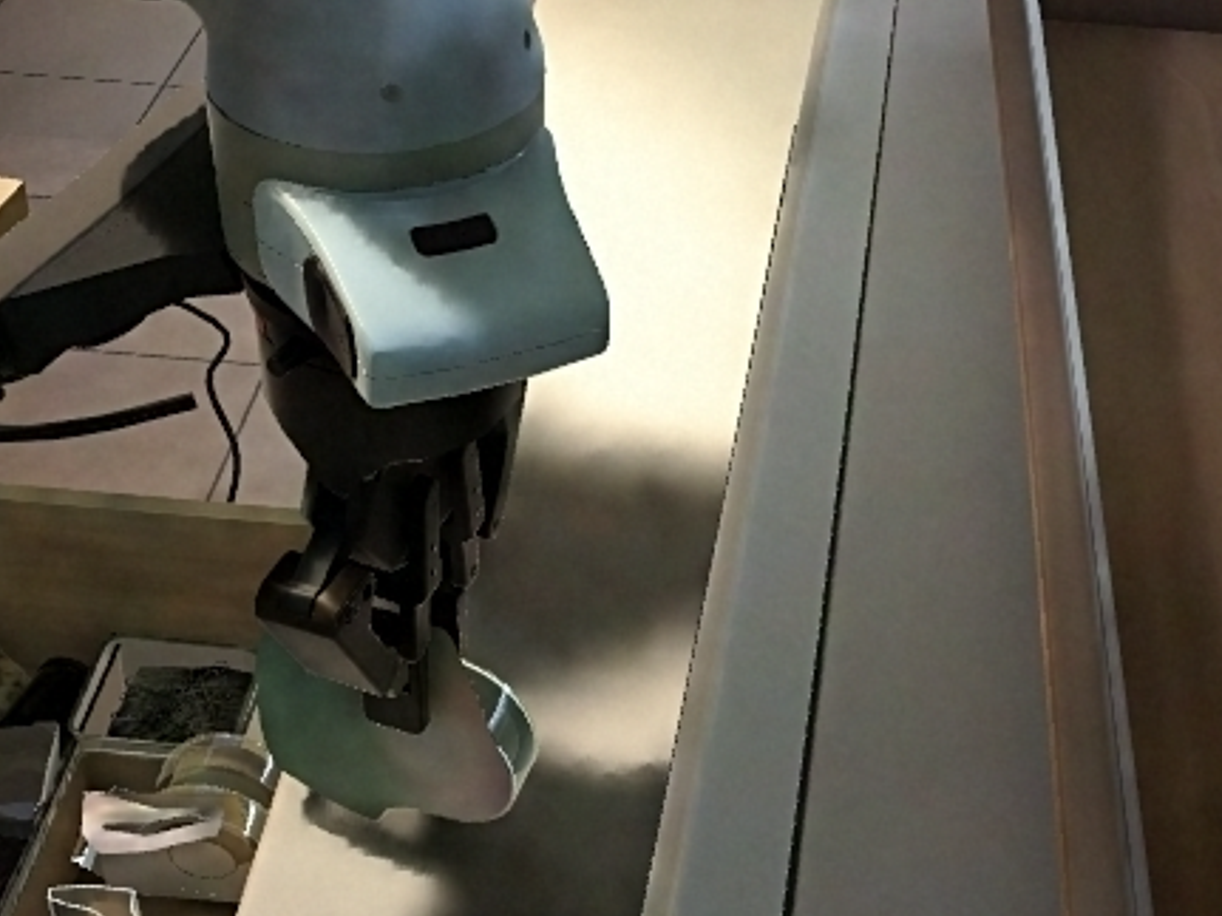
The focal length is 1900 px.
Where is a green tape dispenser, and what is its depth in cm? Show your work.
Pixel: (449, 767)
Opposite edges: (260, 723), (535, 723)
Size in the image = 535 - 260 = 275 px
Real size: about 9.7 cm
Depth = focal length * real size / size in the image = 1900 * 9.7 / 275 = 67.0 cm
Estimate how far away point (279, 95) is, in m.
0.46
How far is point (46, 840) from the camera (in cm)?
85.1
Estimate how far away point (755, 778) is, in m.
0.29
